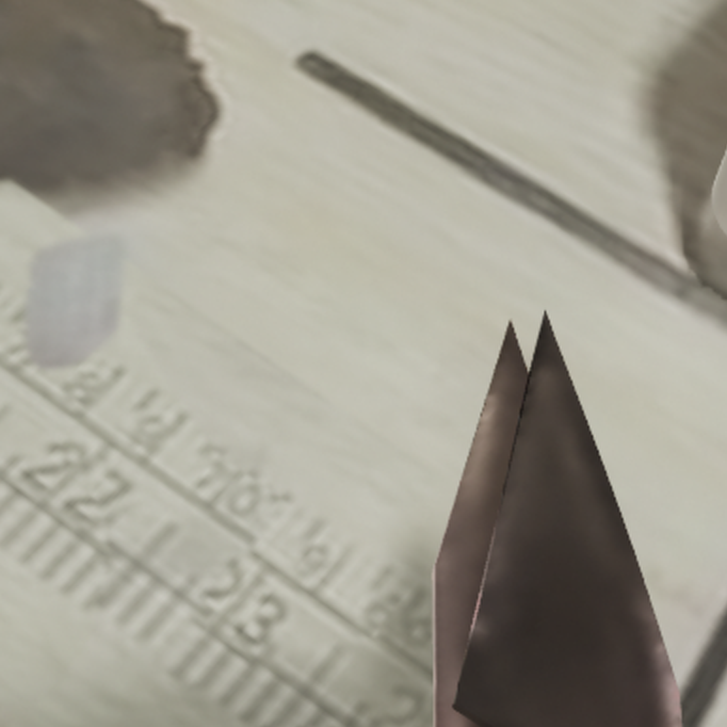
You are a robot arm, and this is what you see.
Quick one: the spot at [722, 206] nearer the lens than the red handled thread snips located at [571, 714]?
No.

What's the camera's distance to the spot at [526, 484]? No need to be exact.
12 cm.

What distance is the spot at [483, 558] from the camera at? No need to be exact.
12 cm.

